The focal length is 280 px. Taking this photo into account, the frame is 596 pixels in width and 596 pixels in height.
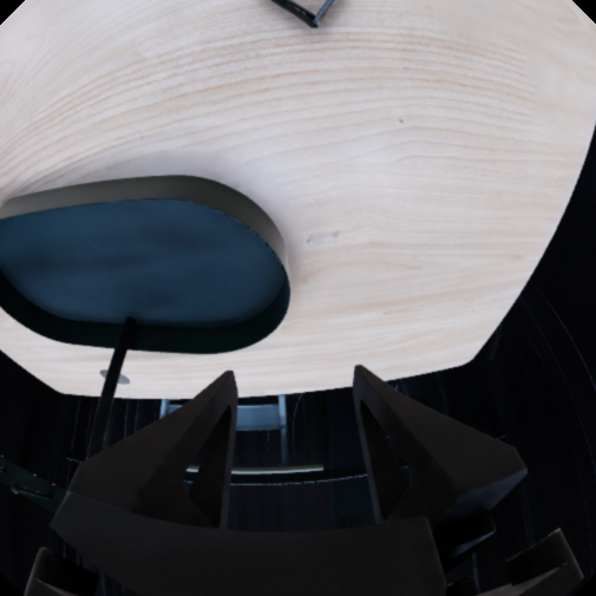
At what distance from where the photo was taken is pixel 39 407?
0.990m

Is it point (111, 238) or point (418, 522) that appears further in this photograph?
point (111, 238)

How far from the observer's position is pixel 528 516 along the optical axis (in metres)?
0.574

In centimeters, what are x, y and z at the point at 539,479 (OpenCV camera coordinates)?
(114.5, 86.0, 75.6)

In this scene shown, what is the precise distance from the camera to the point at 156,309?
0.230m

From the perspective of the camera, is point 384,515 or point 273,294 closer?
point 384,515

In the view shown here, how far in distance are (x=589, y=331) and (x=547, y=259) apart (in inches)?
14.49

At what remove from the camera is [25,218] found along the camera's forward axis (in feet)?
0.448

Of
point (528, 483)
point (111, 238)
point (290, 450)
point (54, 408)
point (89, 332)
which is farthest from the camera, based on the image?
point (290, 450)

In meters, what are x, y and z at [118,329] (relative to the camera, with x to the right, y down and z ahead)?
(-0.179, 0.032, 0.238)

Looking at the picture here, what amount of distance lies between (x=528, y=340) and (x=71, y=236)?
1641mm

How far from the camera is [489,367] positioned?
3.347ft

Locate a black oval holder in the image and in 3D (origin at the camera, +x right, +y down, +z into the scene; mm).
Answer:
(171, 267), at (-95, -23, 194)

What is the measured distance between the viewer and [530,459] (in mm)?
843

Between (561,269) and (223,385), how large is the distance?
1325 mm

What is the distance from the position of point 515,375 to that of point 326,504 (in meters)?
1.392

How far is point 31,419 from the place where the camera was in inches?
35.18

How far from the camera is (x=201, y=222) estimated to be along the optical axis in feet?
0.549
